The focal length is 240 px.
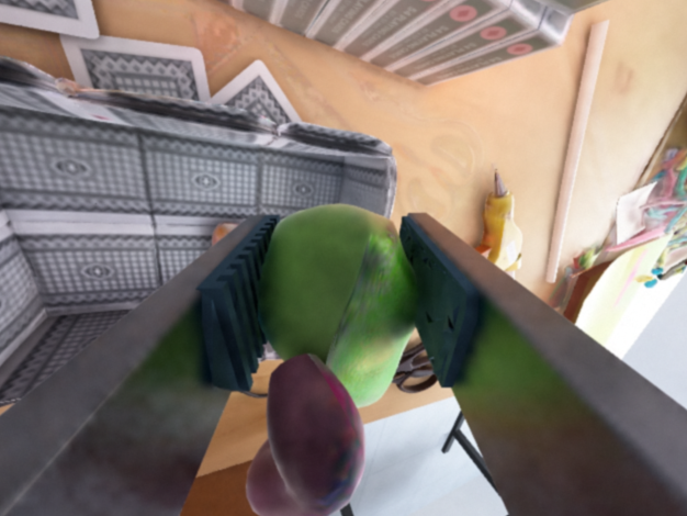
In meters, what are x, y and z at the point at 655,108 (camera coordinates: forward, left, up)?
(0.313, -0.404, 0.193)

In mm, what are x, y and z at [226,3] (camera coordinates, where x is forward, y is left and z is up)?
(123, 60, 131)

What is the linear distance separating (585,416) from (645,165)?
56.9cm

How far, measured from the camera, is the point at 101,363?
0.02 metres

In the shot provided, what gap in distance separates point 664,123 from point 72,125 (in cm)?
62.8

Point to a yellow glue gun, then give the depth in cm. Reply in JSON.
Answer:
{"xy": [496, 222], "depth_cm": 24.6}

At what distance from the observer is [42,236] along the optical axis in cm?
12.6

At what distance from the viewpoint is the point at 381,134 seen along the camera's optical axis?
0.18m

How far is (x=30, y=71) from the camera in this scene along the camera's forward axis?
0.225 ft

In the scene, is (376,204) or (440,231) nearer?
(440,231)

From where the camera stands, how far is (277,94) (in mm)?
146

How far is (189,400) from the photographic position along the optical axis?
0.110 feet

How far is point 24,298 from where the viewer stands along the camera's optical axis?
0.12 m

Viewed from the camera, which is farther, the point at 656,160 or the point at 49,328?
the point at 656,160

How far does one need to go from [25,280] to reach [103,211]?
0.171 feet

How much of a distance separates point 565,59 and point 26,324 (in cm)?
44.7

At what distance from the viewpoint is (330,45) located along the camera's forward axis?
0.479 ft

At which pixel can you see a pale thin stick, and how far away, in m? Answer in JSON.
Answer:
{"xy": [582, 118], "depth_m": 0.252}

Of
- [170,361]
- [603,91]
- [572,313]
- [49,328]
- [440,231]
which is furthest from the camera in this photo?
[572,313]
